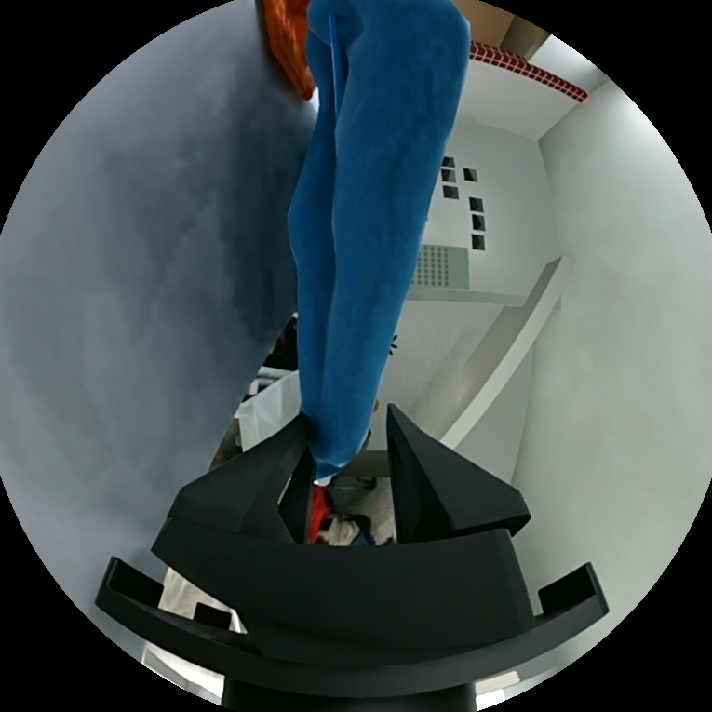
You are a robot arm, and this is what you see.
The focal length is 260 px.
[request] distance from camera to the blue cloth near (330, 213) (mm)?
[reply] 93 mm
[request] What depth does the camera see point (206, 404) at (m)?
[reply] 0.109 m
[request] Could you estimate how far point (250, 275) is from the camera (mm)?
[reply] 155 mm
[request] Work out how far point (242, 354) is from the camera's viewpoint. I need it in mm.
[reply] 149 mm
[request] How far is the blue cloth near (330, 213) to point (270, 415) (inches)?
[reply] 33.4 in
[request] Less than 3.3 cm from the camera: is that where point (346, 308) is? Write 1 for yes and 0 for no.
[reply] 0
